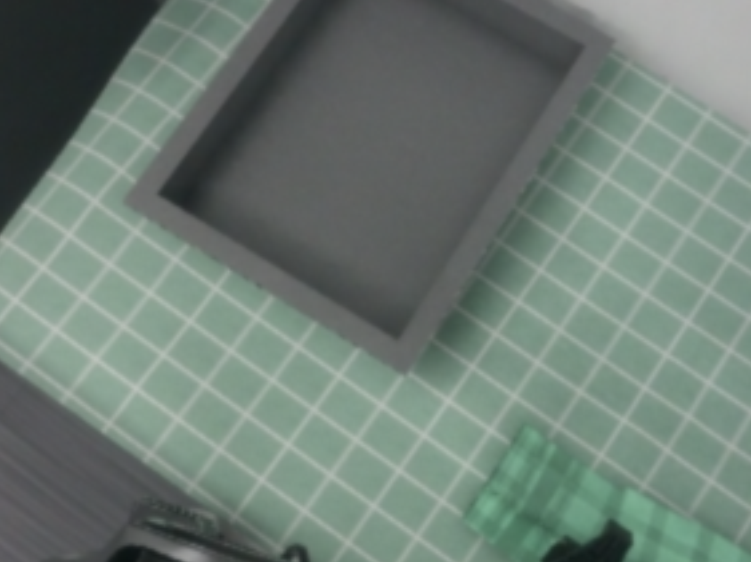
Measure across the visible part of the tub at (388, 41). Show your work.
Physical span ≈ 29.5 cm
Opposite edges: (240, 41), (510, 210)
Apparent span = √((510 - 240)² + (210 - 41)²) = 319 px
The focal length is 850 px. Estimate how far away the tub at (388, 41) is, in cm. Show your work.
Distance from the camera = focal length × physical span / apparent span = 850 × 29.5 / 319 = 78.6 cm
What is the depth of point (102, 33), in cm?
135.3
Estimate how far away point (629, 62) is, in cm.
86.2
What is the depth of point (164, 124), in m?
0.83
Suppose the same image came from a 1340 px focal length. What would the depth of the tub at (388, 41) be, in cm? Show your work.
Distance from the camera = focal length × physical span / apparent span = 1340 × 29.5 / 319 = 123.9 cm
